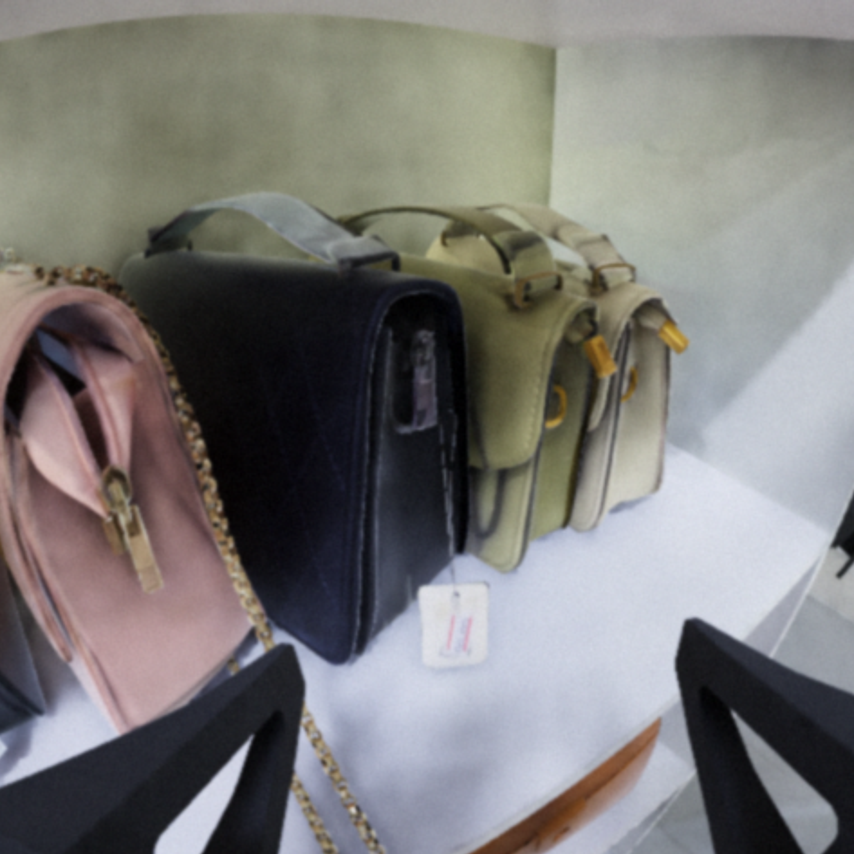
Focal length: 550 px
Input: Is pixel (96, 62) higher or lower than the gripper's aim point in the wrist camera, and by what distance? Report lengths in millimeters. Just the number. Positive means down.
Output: -212
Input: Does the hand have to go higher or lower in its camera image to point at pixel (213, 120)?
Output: up
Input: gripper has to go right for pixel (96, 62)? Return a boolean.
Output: False
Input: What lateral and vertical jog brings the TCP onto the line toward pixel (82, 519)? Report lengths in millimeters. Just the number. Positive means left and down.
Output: 123, -9
